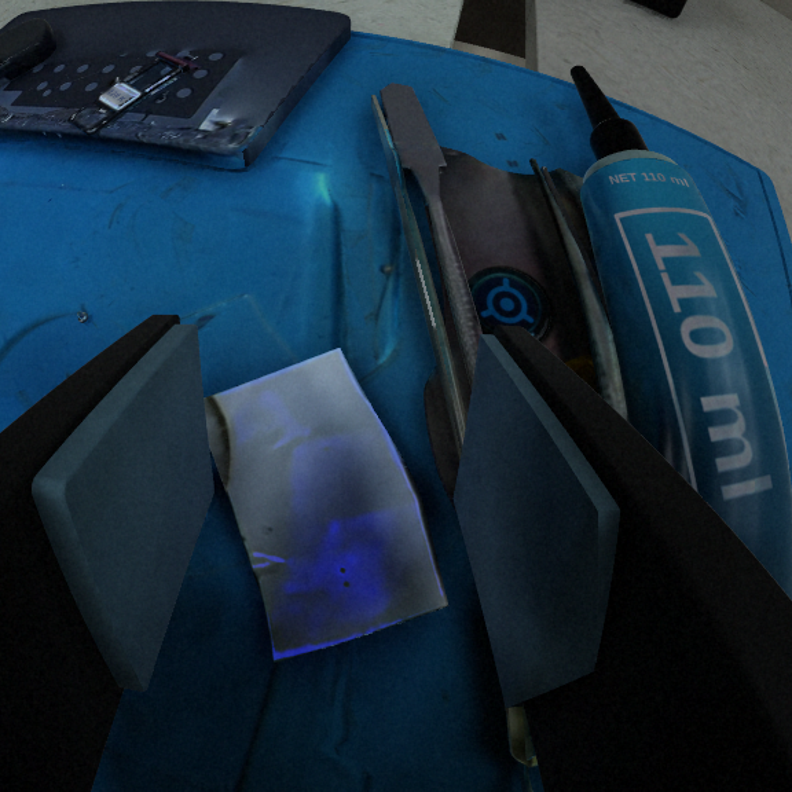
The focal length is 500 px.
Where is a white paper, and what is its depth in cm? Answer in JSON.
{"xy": [312, 495], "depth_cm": 8.0}
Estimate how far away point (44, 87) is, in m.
0.118
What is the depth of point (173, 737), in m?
0.070
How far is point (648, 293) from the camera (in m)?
0.079
